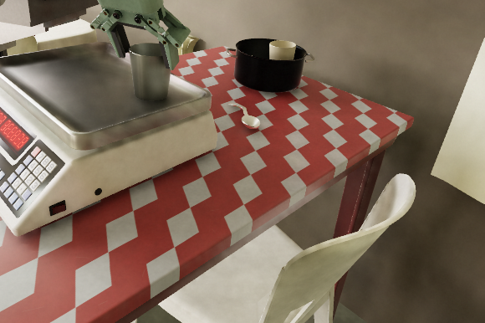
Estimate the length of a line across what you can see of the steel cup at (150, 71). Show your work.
Real size ~ 9.6 cm
Edge pixels: (147, 42), (154, 100)
Size in pixels = sqrt((154 - 147)**2 + (100 - 42)**2) = 58 px
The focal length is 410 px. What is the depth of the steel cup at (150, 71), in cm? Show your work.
Depth = focal length * real size / size in pixels = 410 * 9.6 / 58 = 67.9 cm
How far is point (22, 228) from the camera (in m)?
0.50
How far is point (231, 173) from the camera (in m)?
0.67
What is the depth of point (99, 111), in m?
0.60
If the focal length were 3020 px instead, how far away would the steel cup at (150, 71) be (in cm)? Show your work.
Depth = focal length * real size / size in pixels = 3020 * 9.6 / 58 = 499.9 cm
